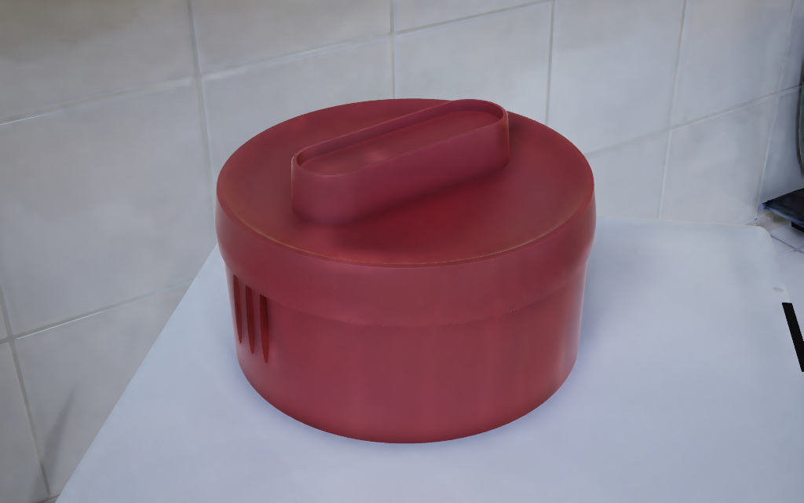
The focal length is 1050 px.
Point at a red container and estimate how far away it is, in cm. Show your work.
Pixel: (460, 222)
Endpoints: (225, 270), (586, 270)
Apparent span = 586 - 225 = 361 px
Actual span ~ 10.5 cm
Depth = focal length * actual span / apparent span = 1050 * 10.5 / 361 = 30.5 cm
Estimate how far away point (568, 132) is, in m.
0.666
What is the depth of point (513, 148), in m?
0.348
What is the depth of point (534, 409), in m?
0.319
